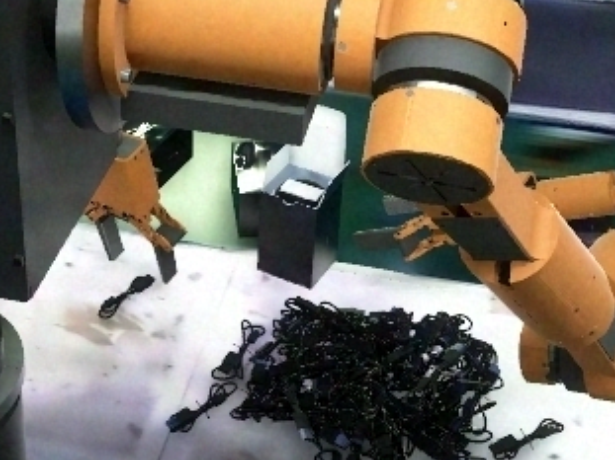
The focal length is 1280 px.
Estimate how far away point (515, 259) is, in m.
0.793
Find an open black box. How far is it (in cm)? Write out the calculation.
Pixel: (283, 231)
Opposite edges: (261, 190), (341, 201)
Apparent size = √((341 - 261)² + (201 - 190)²) = 81 px
Actual size ≈ 9.4 cm
Distance = focal length × actual size / apparent size = 1280 × 9.4 / 81 = 148.5 cm
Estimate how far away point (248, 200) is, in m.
1.548
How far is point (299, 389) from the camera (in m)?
1.341
